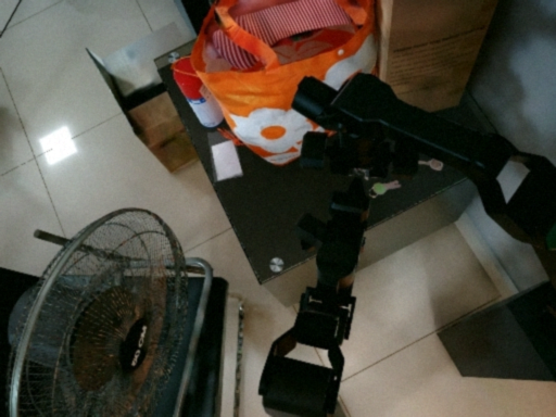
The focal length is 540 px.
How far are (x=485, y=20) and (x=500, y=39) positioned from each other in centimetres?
11.0

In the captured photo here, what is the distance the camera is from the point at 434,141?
0.627 meters

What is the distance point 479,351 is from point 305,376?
0.828m

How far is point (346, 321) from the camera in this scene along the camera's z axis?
2.660 ft

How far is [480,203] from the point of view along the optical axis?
149.4 centimetres

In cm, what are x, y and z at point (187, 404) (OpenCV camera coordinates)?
(-20.9, 45.1, 124.3)

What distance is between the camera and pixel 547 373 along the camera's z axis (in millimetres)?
885

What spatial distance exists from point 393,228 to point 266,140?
1.437 feet

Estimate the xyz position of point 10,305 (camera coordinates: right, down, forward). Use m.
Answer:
(-0.601, 0.218, 1.212)

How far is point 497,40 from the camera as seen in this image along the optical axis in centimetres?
101.3

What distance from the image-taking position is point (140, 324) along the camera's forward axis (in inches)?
38.37

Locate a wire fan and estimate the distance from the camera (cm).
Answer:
(112, 275), 98.1 cm

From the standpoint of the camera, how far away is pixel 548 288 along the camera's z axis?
35.82 inches

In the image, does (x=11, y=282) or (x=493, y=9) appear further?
(x=11, y=282)

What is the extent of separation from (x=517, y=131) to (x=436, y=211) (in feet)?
1.100

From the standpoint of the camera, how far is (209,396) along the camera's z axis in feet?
4.073

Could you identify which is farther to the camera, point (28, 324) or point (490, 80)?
point (490, 80)

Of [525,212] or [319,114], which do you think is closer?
[525,212]

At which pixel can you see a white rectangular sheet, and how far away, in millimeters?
(229, 162), 1224 millimeters
